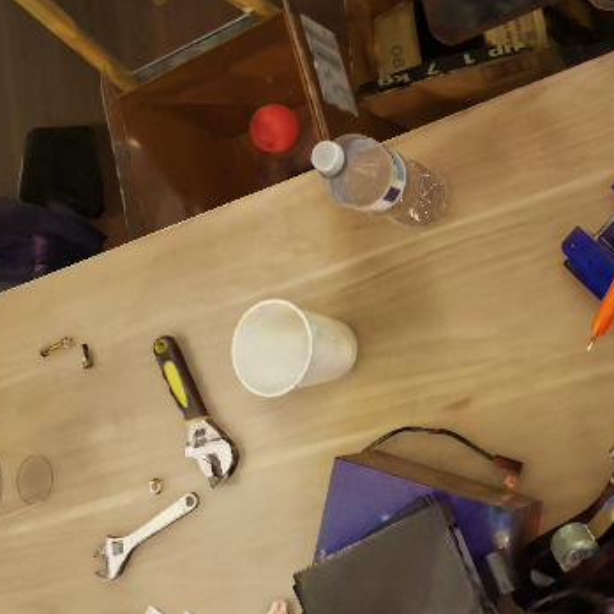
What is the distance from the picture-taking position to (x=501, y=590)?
0.787 metres

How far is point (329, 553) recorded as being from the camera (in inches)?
35.22

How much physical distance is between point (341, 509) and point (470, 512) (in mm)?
123

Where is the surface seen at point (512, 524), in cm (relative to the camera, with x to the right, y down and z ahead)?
(17.2, 17.8, 81.2)

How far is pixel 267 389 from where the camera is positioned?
3.043ft

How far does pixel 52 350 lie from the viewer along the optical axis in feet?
3.913

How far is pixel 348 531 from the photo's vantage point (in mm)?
886

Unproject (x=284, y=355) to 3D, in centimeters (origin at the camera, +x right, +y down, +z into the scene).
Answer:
(-1.9, 4.6, 98.7)

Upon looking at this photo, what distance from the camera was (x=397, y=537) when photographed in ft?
2.684

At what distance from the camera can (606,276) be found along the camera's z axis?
0.775m

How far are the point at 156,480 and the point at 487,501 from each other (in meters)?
0.413

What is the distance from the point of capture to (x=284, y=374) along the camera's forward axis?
971 millimetres
